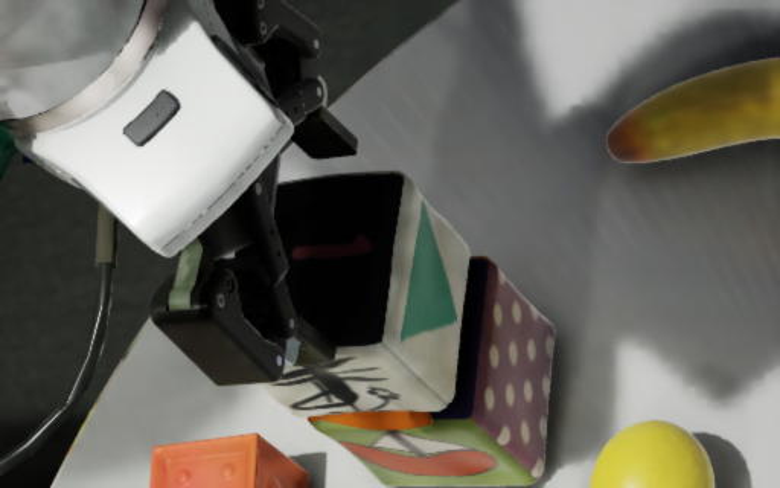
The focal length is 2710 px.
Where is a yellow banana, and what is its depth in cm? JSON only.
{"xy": [744, 109], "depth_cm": 118.9}
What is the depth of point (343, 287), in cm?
108.6
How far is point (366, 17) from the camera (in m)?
2.280
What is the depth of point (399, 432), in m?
1.149
